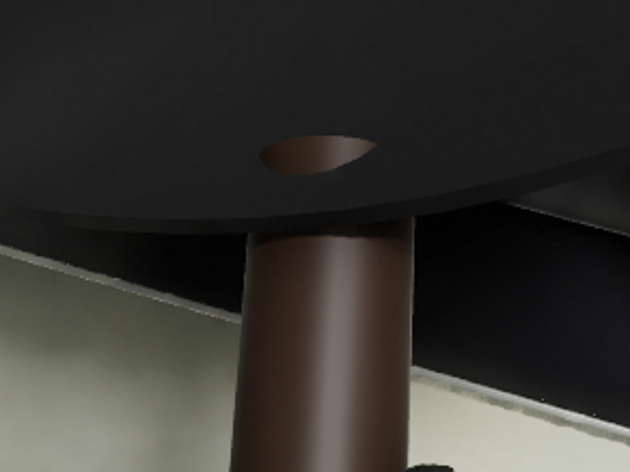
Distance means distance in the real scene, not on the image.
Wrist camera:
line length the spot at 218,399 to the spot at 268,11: 0.153 m
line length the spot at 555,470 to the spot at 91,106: 0.169 m
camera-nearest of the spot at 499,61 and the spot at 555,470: The spot at 499,61
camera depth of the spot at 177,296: 0.275 m
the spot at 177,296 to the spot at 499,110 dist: 0.181 m
